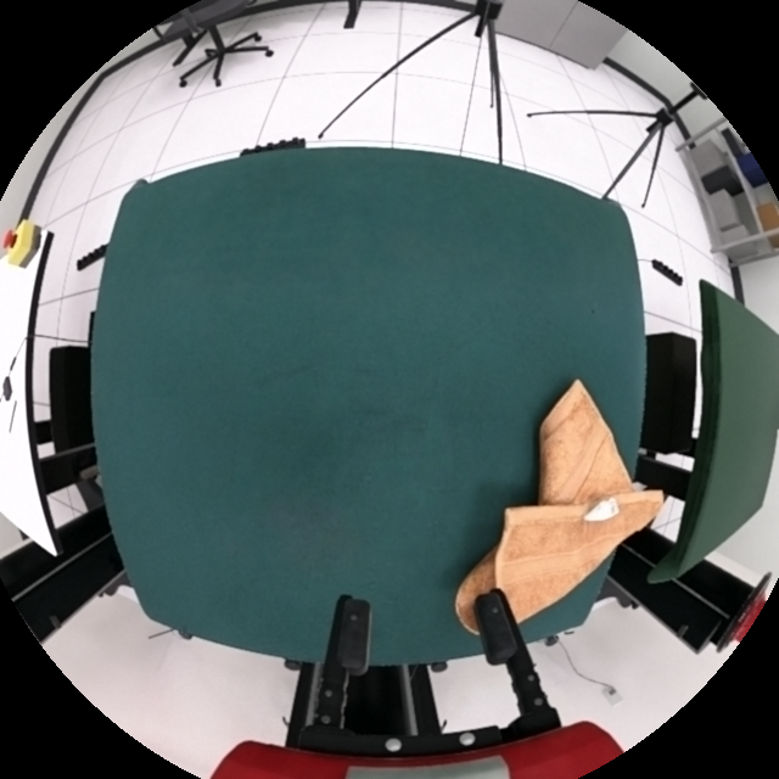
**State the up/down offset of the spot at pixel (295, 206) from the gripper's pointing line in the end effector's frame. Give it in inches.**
9.2 inches up

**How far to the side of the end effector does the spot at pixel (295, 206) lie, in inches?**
4.3 inches to the left

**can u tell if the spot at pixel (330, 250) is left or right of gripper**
Left

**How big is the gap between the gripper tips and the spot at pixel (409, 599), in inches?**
10.3 inches

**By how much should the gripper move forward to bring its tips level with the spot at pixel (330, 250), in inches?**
8.7 inches

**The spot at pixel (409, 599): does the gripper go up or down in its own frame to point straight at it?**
Down

